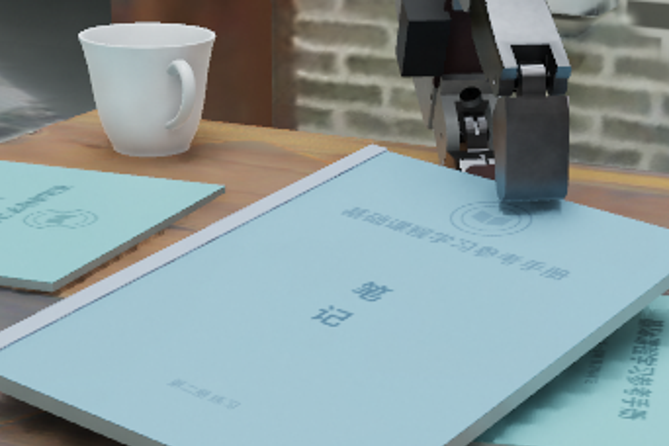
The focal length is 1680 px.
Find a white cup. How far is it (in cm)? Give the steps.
Location: (153, 98)
Edges: (93, 89), (205, 89)
Size in the image = 205 − 93 = 112 px
True size ≈ 7.3 cm
Depth = focal length × true size ÷ size in the image = 1680 × 7.3 ÷ 112 = 109.5 cm
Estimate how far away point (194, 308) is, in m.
0.759
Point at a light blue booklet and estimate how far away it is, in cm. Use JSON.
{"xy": [372, 263], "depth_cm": 80.1}
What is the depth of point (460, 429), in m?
0.670
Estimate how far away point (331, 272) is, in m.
0.792
